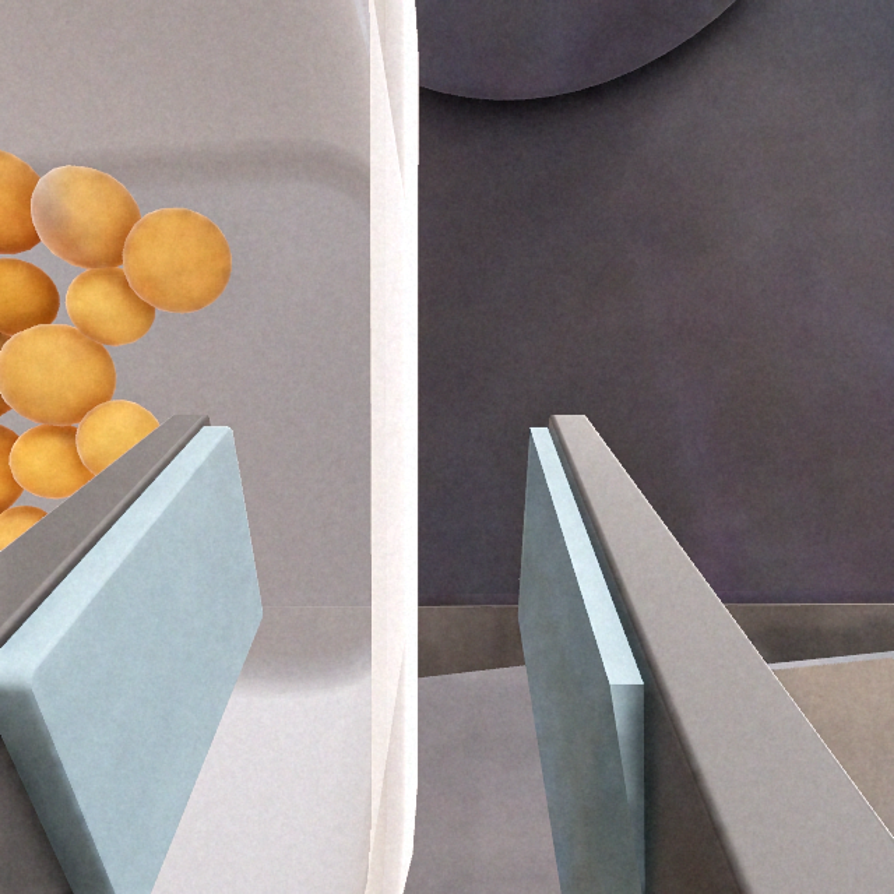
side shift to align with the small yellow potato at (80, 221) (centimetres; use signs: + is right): -7.5
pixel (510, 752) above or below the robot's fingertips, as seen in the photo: below
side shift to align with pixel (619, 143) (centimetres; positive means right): +5.0
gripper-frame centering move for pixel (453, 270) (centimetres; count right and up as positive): (+1.0, +1.7)
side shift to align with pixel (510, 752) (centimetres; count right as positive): +3.7
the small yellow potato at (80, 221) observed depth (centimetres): 13.5
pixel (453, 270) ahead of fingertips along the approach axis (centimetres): 9.2
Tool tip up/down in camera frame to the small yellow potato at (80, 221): up
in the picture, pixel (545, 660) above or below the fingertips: below
